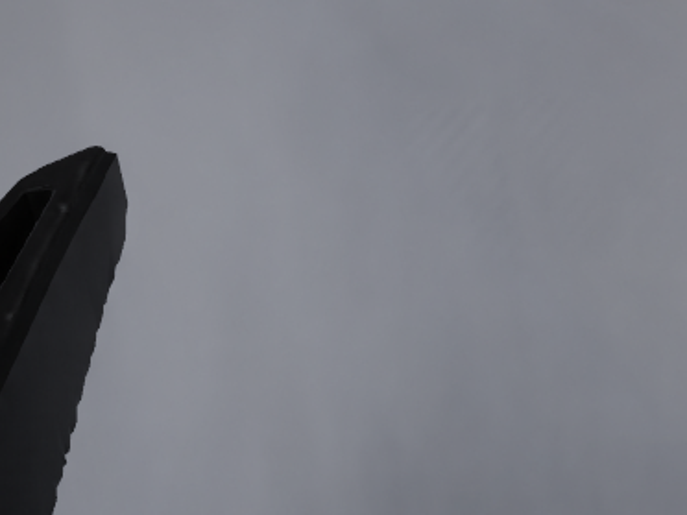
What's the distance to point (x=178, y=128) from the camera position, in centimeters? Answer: 31.3 cm.
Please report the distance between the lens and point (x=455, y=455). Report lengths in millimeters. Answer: 291 mm.
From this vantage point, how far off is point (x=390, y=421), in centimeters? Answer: 29.3 cm.
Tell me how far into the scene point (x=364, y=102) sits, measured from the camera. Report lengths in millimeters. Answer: 312 mm.
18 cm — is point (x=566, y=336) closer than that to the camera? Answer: No.
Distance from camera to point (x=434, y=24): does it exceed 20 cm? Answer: Yes.
